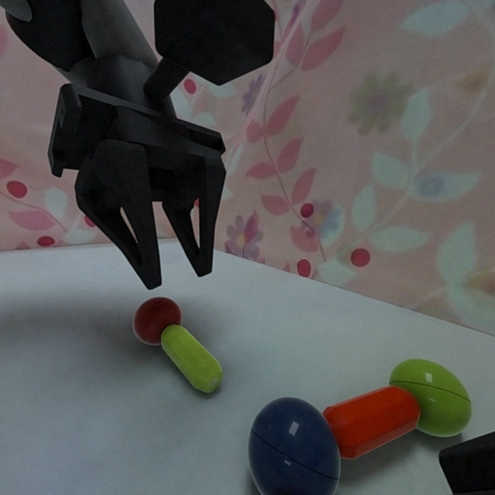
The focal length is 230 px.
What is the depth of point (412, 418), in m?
0.10
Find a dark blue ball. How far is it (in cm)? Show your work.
Position in the image: (305, 448)
Opposite edges: (248, 445), (338, 445)
Span in the image = 338 − 248 = 90 px
True span ≈ 3.3 cm
Distance from the camera = focal length × true span ÷ span in the image = 230 × 3.3 ÷ 90 = 8.4 cm
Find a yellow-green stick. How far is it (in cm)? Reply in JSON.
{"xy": [182, 345], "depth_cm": 14.5}
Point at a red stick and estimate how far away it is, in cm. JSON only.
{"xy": [389, 407], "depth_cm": 10.3}
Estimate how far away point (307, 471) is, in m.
0.07
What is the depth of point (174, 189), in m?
0.18
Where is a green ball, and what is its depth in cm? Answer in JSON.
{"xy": [438, 390], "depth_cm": 11.0}
